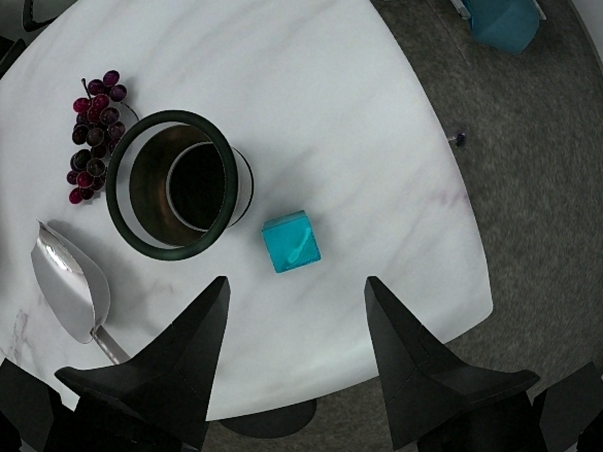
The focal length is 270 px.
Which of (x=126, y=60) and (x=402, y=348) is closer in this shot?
(x=402, y=348)

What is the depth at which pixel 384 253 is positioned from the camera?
9.94 inches

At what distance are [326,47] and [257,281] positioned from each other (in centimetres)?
24.3

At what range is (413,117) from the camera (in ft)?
0.77

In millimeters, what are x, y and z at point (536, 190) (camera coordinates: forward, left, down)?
(1008, -1248, -185)

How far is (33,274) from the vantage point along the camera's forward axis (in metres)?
0.24

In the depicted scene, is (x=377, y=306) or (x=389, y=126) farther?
(x=389, y=126)

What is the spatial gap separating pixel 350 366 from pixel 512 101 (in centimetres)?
145.6

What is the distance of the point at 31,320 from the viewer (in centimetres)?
24.5

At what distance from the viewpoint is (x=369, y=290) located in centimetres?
10.6

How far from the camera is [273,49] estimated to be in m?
0.22

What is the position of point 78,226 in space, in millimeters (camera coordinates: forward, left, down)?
(233, 260, 0)

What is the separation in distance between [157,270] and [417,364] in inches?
10.10

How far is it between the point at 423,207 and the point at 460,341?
124.1 cm

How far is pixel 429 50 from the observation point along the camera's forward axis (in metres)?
0.90

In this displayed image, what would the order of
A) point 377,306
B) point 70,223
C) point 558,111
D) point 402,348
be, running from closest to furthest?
1. point 402,348
2. point 377,306
3. point 70,223
4. point 558,111

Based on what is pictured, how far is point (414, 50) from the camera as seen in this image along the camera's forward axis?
0.90 meters
